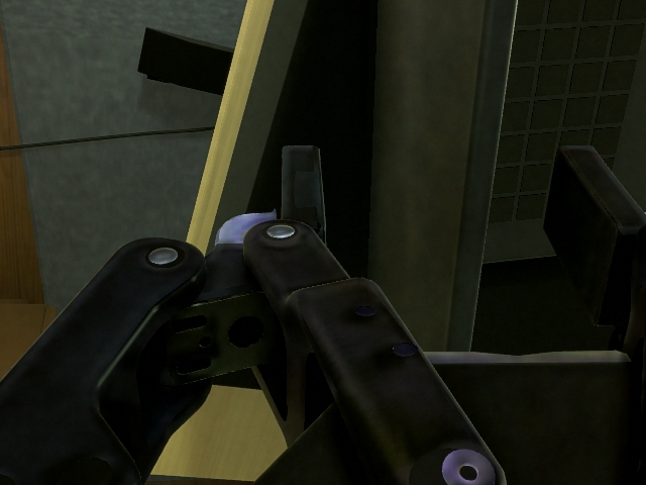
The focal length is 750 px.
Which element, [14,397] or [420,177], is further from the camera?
[420,177]

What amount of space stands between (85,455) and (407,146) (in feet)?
0.57

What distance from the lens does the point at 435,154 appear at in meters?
0.18

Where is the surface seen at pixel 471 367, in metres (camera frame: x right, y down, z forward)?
(0.019, 0.016, 0.097)

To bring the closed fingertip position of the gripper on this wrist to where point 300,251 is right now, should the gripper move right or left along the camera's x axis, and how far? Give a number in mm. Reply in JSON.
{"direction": "left", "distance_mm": 28}

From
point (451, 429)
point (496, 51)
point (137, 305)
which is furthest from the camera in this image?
point (496, 51)

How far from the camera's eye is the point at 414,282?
22.2 cm

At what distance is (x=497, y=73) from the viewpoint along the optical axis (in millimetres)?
132

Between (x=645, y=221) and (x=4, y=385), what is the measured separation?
0.344 ft

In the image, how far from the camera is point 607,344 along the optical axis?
0.52m

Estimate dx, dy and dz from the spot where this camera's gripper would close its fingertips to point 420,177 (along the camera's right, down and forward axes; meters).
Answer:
(0.002, -0.004, 0.038)

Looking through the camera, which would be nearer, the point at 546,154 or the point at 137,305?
the point at 137,305

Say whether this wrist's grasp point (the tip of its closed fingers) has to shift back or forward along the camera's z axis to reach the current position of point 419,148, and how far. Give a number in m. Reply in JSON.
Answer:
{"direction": "forward", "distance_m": 0.040}

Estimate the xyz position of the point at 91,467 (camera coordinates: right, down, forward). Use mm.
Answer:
(-24, 24, 79)

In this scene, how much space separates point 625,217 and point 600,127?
301 millimetres

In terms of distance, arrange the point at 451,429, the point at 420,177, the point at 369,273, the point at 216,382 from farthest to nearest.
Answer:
the point at 216,382 > the point at 369,273 > the point at 420,177 > the point at 451,429

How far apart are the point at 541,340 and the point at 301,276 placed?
1.419 feet

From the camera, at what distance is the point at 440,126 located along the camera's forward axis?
17.4 centimetres

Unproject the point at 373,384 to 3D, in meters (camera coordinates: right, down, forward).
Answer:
(0.006, 0.016, 0.083)

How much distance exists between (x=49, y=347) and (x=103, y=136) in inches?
54.68

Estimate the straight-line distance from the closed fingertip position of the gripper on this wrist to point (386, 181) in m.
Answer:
0.14

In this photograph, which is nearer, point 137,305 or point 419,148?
point 137,305

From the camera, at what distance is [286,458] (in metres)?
0.08

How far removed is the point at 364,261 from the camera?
1.470 feet

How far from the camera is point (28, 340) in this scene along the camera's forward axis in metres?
1.45

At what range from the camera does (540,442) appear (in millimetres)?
86

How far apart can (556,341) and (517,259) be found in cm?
9.5
